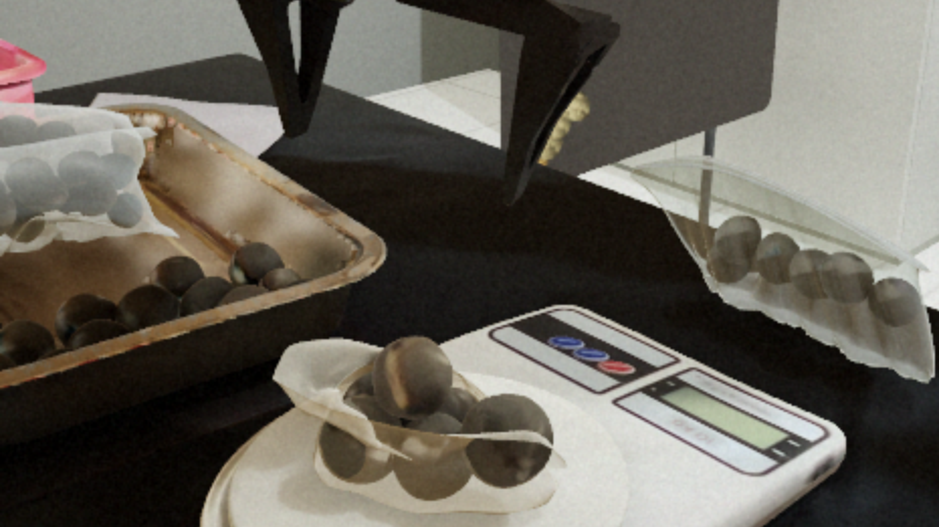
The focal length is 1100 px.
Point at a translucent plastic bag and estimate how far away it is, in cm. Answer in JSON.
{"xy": [316, 370], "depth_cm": 40.1}
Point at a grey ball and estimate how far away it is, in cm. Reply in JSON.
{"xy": [406, 374], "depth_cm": 37.0}
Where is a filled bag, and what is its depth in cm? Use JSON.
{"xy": [71, 184], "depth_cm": 59.0}
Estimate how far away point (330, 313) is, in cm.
52.4
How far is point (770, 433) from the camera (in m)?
0.441
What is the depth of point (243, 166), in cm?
64.3
